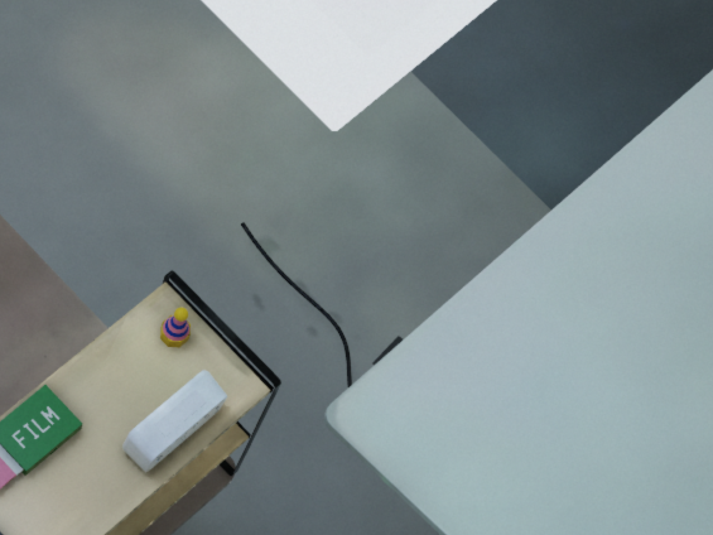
[request] Find the true width of the film pack @ column 24, row 434. In m, please. No need to be exact.
[reply] 0.1 m.
[request] What's the camera depth reading for the white digital clock @ column 147, row 454 in m? No need to be exact.
[reply] 2.8 m.
[request] Give the depth of the film pack @ column 24, row 434 relative to the camera. In m, please. No need to be exact.
[reply] 2.9 m.
